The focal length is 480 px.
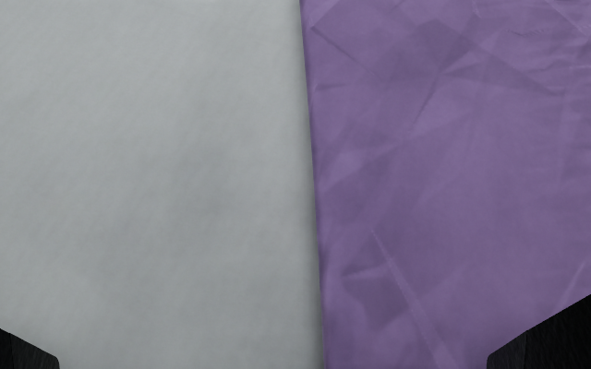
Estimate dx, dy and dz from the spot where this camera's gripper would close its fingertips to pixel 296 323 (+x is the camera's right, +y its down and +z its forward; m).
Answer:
(0.006, 0.007, 0.037)

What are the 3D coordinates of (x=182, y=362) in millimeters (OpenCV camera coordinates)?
(-31, 48, 131)

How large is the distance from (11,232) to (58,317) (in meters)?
0.032

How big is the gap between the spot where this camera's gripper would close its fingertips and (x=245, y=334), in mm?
38

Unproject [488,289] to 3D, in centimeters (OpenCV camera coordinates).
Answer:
(5.4, 2.9, 13.5)

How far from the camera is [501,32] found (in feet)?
0.576

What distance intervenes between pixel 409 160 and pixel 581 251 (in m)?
0.056

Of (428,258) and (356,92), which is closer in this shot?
(428,258)

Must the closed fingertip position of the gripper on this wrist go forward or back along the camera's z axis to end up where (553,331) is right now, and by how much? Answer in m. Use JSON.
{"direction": "back", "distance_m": 0.024}

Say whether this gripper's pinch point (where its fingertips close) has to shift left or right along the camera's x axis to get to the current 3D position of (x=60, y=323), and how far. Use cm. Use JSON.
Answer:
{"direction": "left", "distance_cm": 6.0}

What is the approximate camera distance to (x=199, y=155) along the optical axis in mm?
158

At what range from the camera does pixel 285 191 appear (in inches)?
6.01

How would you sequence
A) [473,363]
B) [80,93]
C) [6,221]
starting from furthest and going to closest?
[80,93] > [6,221] > [473,363]

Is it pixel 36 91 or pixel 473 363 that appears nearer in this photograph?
pixel 473 363

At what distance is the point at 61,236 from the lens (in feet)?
0.480

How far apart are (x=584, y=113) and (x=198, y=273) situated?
0.446ft

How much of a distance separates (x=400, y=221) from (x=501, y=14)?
9.4cm

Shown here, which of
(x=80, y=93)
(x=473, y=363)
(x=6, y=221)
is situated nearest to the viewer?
(x=473, y=363)

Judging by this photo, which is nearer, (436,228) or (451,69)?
(436,228)

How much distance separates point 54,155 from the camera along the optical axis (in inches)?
6.23

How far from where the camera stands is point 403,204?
14.6 cm

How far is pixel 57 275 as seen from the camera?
5.55 inches

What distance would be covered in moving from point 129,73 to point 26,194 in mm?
54

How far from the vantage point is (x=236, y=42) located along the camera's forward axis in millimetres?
179

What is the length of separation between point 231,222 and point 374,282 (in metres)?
0.047

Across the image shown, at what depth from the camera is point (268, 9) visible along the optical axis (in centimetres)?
18.6

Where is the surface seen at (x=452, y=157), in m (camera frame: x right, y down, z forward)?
(0.050, -0.009, 0.154)
